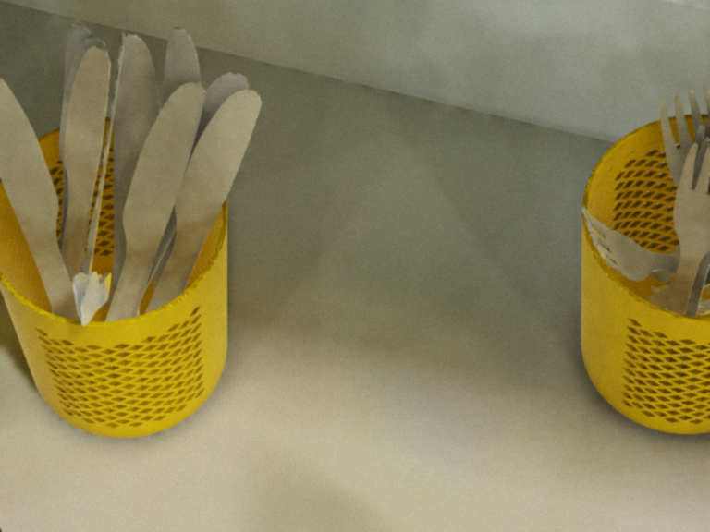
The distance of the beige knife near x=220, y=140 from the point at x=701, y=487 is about ten inches.
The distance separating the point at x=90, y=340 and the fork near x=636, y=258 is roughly eight inches.
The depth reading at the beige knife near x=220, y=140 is thirty-eight inches.
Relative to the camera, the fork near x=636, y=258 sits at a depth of thirty-nine inches.
